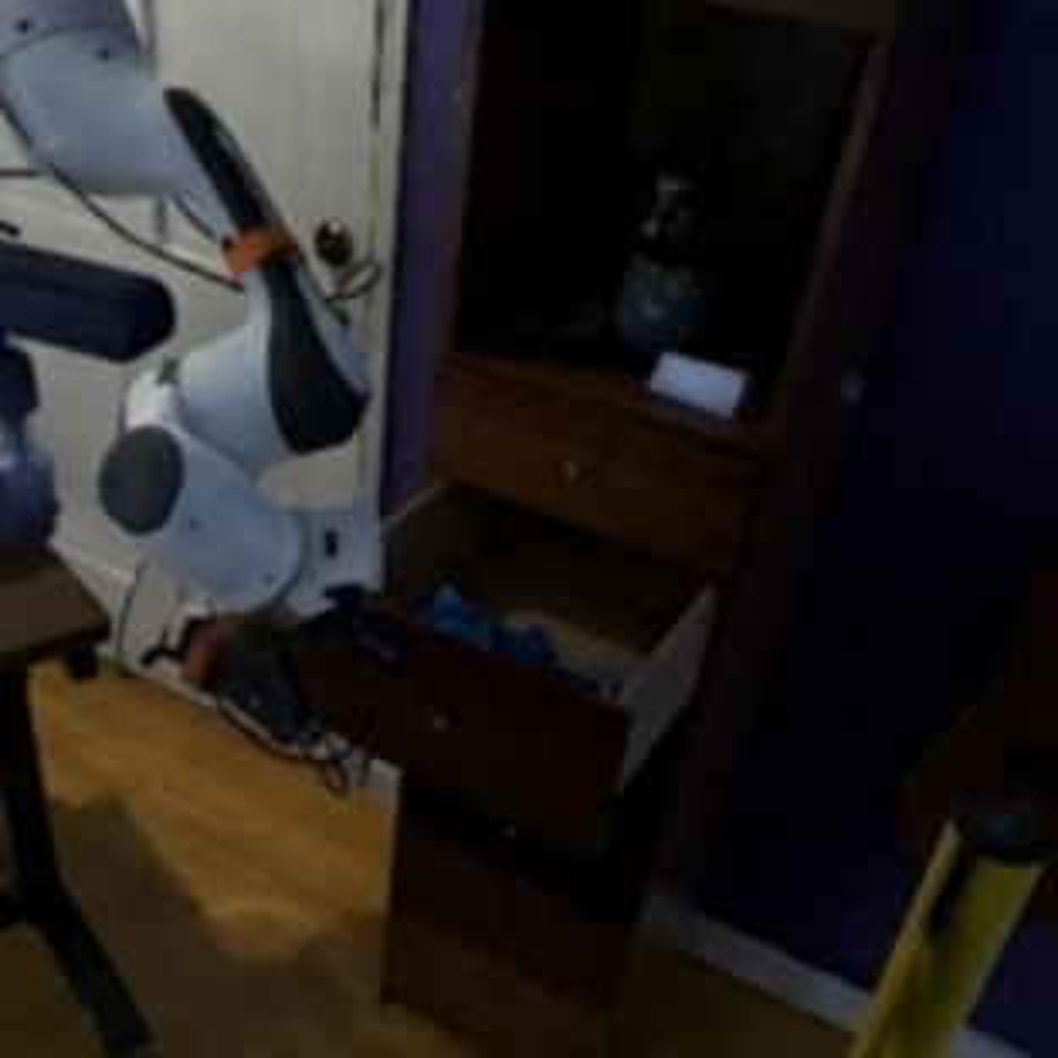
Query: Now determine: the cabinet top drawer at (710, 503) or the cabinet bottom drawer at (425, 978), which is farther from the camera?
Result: cabinet bottom drawer
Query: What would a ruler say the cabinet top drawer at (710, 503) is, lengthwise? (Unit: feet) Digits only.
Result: 1.2
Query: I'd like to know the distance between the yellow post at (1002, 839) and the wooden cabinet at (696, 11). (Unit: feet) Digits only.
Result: 3.2
